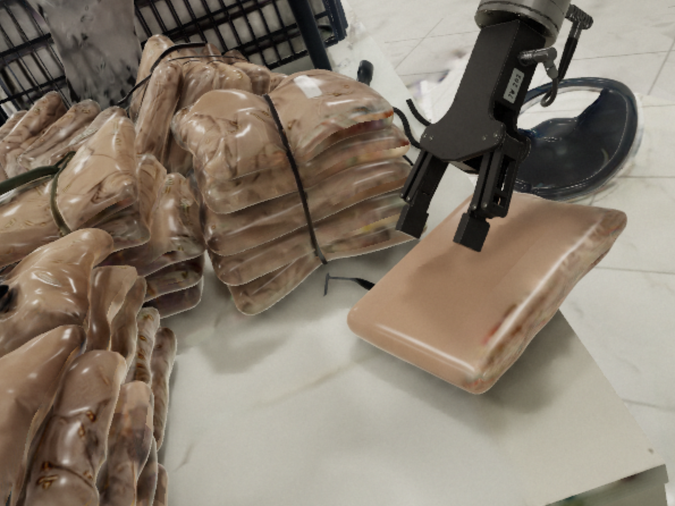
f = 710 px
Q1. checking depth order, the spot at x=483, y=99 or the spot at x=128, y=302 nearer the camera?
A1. the spot at x=483, y=99

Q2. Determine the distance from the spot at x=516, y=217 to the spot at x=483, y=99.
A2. about 11.0 centimetres

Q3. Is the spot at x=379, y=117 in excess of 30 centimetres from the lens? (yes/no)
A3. yes

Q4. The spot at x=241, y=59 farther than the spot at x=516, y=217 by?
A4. about 31.0 centimetres

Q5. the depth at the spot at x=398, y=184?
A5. about 58.2 centimetres

